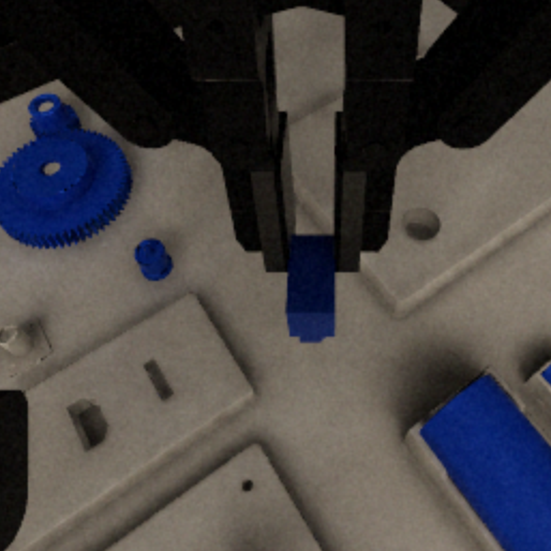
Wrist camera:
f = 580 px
I want to know how far pixel (41, 517) is from the camera.
Answer:
around 217 mm
From where this photo was taken, how far away is pixel (161, 67)?
Answer:
around 118 mm
Pixel (271, 498) or the large blue cylinder located at (526, 522), which one's closer?
Answer:
the large blue cylinder located at (526, 522)
For this image, determine the depth of pixel (477, 41).
Answer:
around 114 mm
For pixel (522, 541) and pixel (127, 245), which is farther from the camera?
Answer:
pixel (127, 245)
